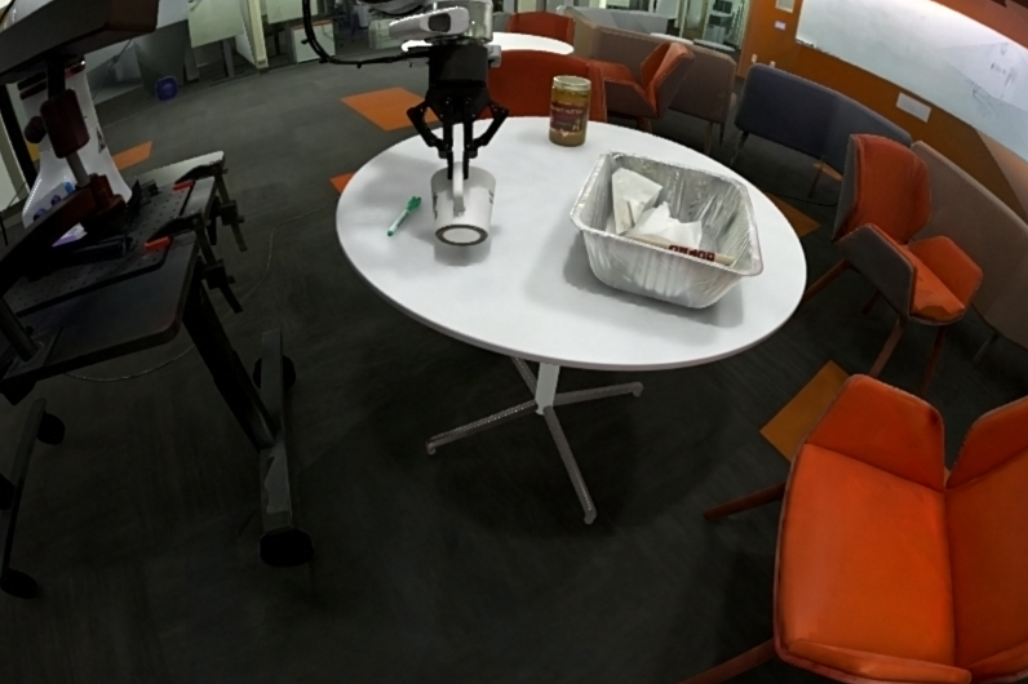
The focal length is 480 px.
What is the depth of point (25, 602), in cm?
79.7
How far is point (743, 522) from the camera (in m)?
1.146
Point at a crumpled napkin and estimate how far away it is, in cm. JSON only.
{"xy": [645, 194], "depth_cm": 73.9}
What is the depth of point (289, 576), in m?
1.028
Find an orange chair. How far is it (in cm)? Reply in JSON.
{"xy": [913, 576], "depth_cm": 55.8}
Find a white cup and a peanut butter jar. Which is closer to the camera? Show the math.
White cup: at (473, 222), depth ≈ 62.1 cm
Peanut butter jar: at (572, 116), depth ≈ 96.8 cm
Compare the depths: 62.1 < 96.8
Answer: white cup
